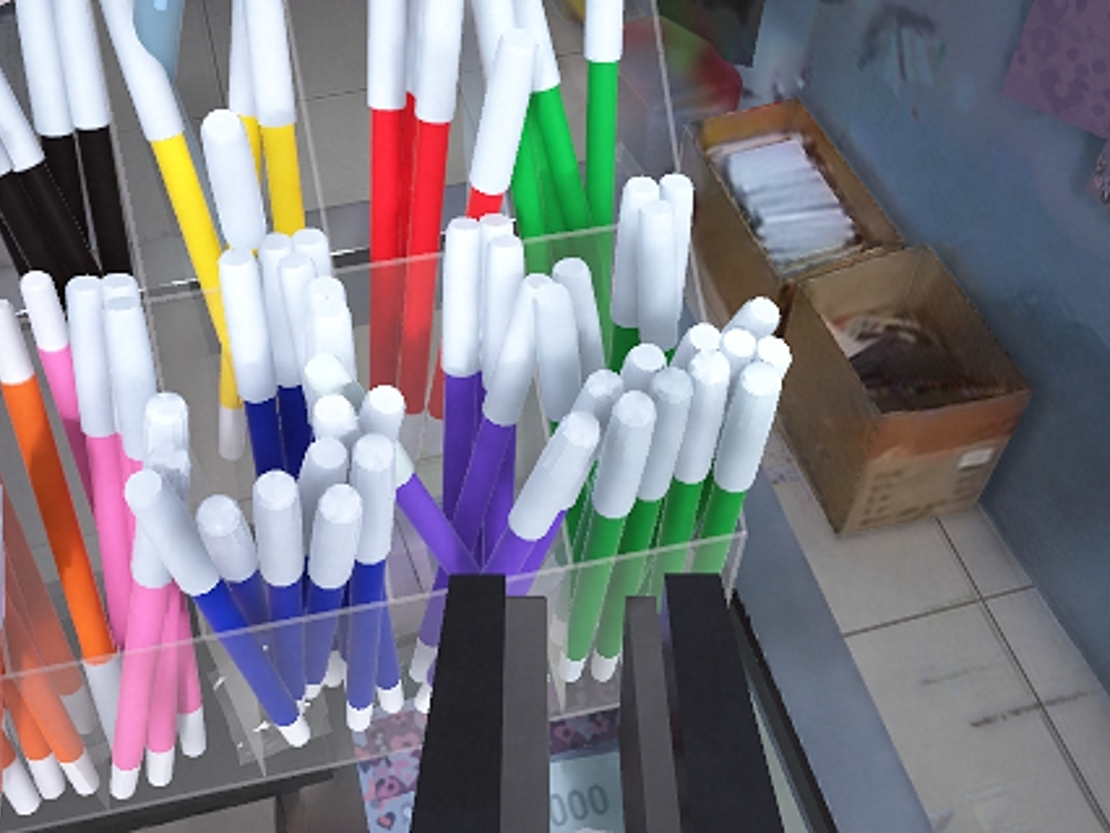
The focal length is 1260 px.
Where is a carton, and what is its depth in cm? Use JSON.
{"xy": [868, 420], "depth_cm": 149.8}
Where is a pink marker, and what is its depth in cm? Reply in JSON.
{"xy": [61, 378], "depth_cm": 29.5}
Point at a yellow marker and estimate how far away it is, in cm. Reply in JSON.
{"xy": [280, 183], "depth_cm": 32.1}
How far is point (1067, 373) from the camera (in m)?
1.443
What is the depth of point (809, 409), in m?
1.658
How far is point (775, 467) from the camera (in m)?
1.737
